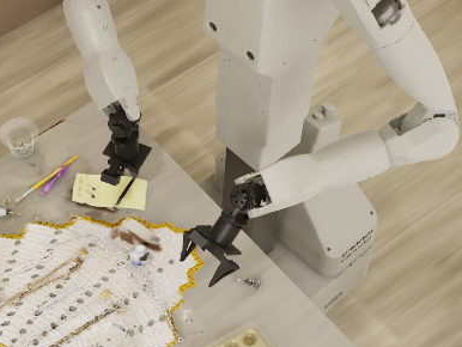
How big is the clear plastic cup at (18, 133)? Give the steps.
True size ~ 9.6 cm
Endpoints: (7, 122), (33, 148)
Size in the image = sqrt((33 - 7)**2 + (148 - 122)**2) = 37 px
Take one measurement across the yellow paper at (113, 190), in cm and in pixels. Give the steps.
True size ~ 18.3 cm
Endpoints: (73, 188), (145, 193)
Size in the image = sqrt((145 - 73)**2 + (193 - 188)**2) = 72 px
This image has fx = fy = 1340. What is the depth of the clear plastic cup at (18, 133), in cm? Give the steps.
Distance = focal length * true size / size in the image = 1340 * 9.6 / 37 = 347.7 cm
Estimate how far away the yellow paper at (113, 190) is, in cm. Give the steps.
Distance = focal length * true size / size in the image = 1340 * 18.3 / 72 = 340.6 cm
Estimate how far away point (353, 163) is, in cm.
294.9
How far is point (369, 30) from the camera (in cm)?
279.6
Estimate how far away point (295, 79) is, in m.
3.195
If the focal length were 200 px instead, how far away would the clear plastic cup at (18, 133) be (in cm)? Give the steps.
Distance = focal length * true size / size in the image = 200 * 9.6 / 37 = 51.9 cm
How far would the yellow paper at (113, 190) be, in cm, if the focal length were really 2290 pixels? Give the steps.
Distance = focal length * true size / size in the image = 2290 * 18.3 / 72 = 582.0 cm
